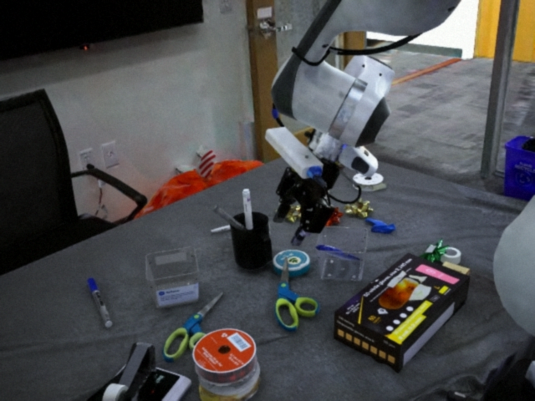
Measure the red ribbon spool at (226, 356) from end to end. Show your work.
Real size ~ 9.5 cm
Opposite edges: (194, 362), (255, 351)
Size in pixels = sqrt((255 - 194)**2 + (362 - 351)**2) = 62 px
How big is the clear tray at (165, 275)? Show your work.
Real size ~ 11.7 cm
Opposite edges: (168, 250), (178, 304)
Size in pixels = sqrt((178 - 168)**2 + (304 - 250)**2) = 55 px
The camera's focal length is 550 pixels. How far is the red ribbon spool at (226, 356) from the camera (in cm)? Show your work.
Distance = focal length * real size / size in pixels = 550 * 9.5 / 62 = 84.3 cm
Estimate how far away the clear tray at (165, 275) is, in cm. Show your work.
Distance = focal length * real size / size in pixels = 550 * 11.7 / 55 = 117.0 cm
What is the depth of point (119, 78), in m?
2.57
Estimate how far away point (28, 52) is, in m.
2.15
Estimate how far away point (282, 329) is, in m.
1.00
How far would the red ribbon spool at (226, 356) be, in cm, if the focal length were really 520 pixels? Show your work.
Distance = focal length * real size / size in pixels = 520 * 9.5 / 62 = 79.7 cm
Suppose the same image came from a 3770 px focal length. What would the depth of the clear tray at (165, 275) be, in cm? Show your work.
Distance = focal length * real size / size in pixels = 3770 * 11.7 / 55 = 802.0 cm
